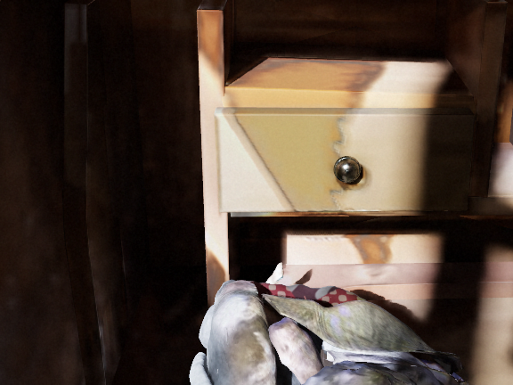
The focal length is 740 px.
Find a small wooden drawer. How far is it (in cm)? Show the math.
Position in the image: (382, 167)
Edges: (216, 159), (471, 159)
Apparent size = 471 - 216 = 255 px
Real size ≈ 19.9 cm
Depth = focal length * real size / apparent size = 740 * 19.9 / 255 = 57.7 cm
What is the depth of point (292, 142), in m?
0.56
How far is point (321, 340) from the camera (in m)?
0.62
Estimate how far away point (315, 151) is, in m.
0.57
